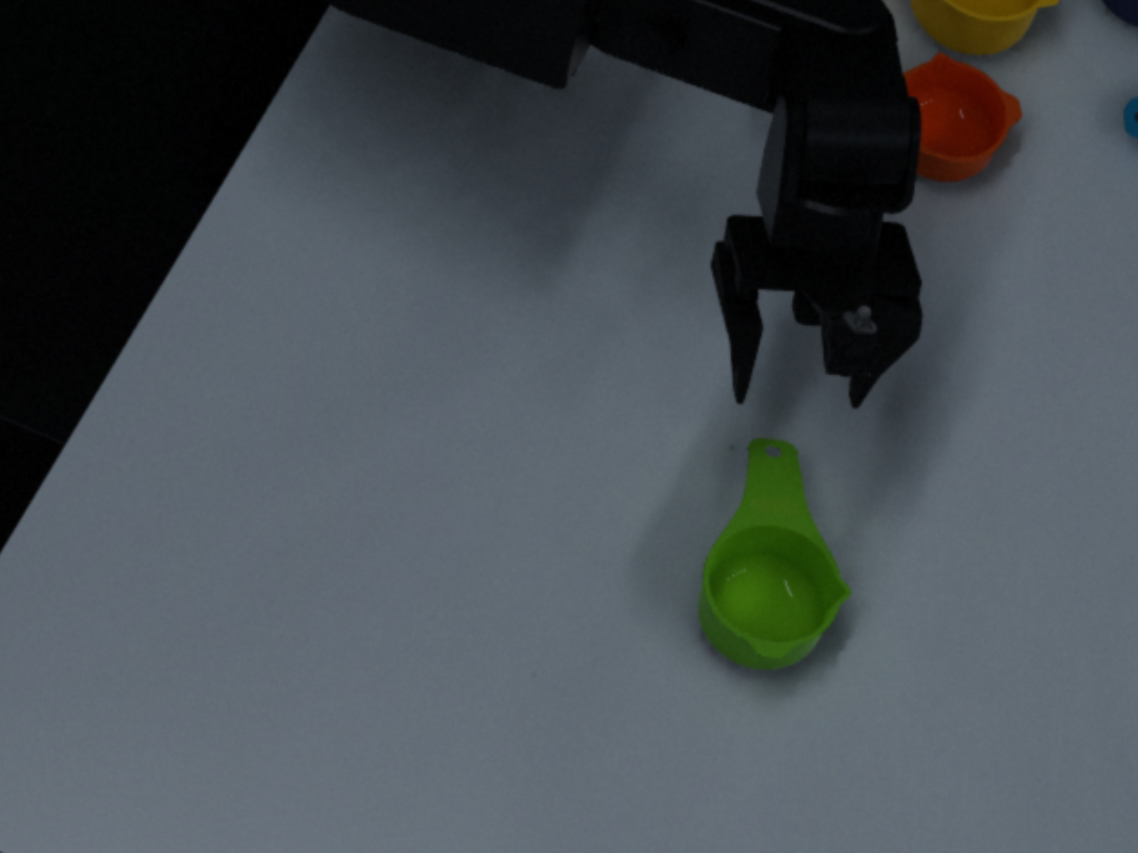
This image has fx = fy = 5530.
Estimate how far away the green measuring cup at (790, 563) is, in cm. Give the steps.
Physical span ≈ 7.7 cm
Endpoints: (719, 536), (846, 584)
Span in the image = √((846 - 719)² + (584 - 536)²) = 136 px
Distance from the camera = focal length × physical span / span in the image = 5530 × 7.7 / 136 = 313.1 cm
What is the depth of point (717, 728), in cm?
309.8
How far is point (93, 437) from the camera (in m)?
3.108
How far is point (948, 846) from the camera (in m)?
3.091
